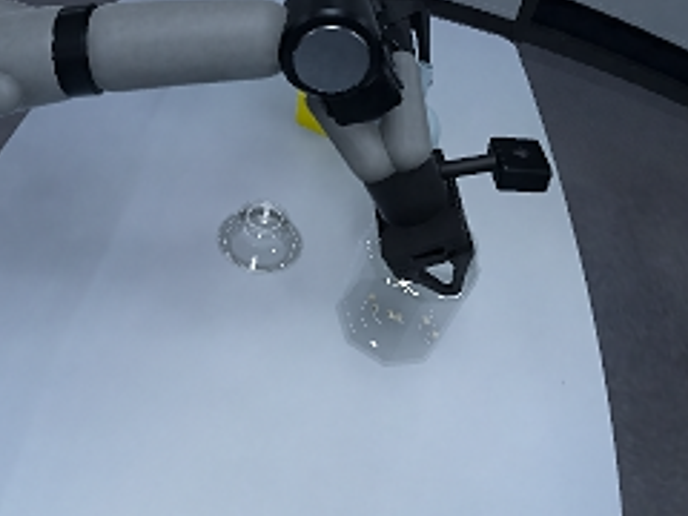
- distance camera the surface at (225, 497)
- ~49.6 cm.
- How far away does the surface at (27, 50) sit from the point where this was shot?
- ~33.5 cm.
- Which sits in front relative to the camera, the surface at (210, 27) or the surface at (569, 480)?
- The surface at (210, 27).
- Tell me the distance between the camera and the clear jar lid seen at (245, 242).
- ~65.5 cm.
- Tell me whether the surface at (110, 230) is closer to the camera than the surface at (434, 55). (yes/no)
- Yes.
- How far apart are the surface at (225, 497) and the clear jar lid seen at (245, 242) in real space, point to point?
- ~27.5 cm.
